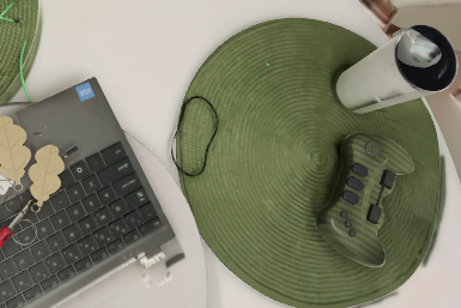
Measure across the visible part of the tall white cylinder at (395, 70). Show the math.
Actual size ≈ 7.6 cm
Edges: (387, 41), (404, 101)
Size in pixels = sqrt((404 - 387)^2 + (101 - 41)^2) = 62 px
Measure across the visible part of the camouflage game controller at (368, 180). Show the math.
Actual size ≈ 16.0 cm
Edges: (345, 256), (382, 136)
Size in pixels = sqrt((382 - 345)^2 + (256 - 136)^2) = 126 px
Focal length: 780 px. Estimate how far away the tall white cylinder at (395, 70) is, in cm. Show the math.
Depth = focal length * actual size / size in pixels = 780 * 7.6 / 62 = 95.6 cm
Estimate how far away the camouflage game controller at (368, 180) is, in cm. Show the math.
Depth = focal length * actual size / size in pixels = 780 * 16.0 / 126 = 99.0 cm
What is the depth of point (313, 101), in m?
1.041
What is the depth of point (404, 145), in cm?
105.8
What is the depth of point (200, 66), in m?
1.012
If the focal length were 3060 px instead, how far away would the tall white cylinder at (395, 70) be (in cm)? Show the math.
Depth = focal length * actual size / size in pixels = 3060 * 7.6 / 62 = 375.1 cm
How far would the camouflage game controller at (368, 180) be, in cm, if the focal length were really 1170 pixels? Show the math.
Depth = focal length * actual size / size in pixels = 1170 * 16.0 / 126 = 148.6 cm
